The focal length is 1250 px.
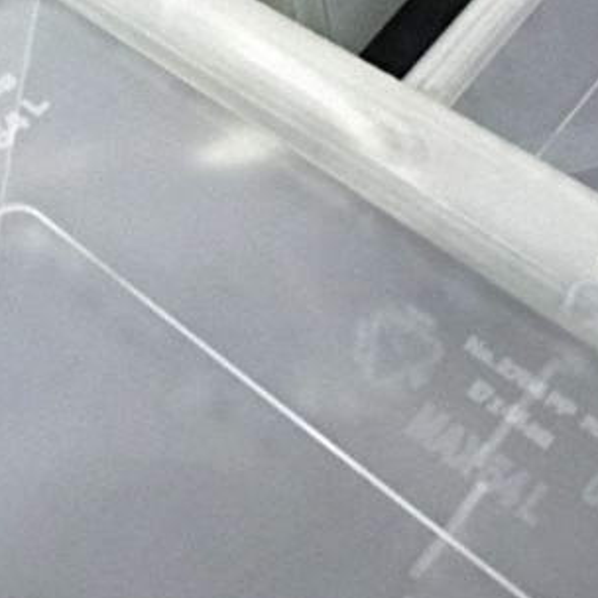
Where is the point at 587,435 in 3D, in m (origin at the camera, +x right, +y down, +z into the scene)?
(0.063, 0.030, 0.288)

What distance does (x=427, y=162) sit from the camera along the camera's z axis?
313 millimetres

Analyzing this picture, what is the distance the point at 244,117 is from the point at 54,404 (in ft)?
0.301

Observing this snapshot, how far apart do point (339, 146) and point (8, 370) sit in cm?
10.1

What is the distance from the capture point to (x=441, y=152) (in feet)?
1.028

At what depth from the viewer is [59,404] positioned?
309 millimetres

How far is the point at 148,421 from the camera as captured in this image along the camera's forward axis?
0.305 meters

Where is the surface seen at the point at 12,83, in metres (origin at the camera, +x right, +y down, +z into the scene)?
(-0.082, -0.062, 0.351)

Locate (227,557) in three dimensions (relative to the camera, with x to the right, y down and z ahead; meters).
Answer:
(-0.017, 0.058, 0.289)

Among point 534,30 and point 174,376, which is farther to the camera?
point 534,30

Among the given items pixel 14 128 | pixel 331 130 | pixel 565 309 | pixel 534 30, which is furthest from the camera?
pixel 534 30

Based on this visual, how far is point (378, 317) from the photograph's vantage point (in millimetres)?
307

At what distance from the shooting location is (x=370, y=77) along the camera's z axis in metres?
0.327

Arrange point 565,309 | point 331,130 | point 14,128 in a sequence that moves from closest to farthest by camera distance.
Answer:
point 565,309 < point 331,130 < point 14,128

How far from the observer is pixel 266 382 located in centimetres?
30.6

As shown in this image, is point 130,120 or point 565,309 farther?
point 130,120

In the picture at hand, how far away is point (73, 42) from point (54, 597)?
0.157m

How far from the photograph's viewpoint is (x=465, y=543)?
0.284 m

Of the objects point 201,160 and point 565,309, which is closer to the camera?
point 565,309

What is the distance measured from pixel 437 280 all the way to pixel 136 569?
0.098 m

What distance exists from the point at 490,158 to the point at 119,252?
0.320 ft

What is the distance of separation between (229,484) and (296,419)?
2.2 cm

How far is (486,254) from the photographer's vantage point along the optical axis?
302mm
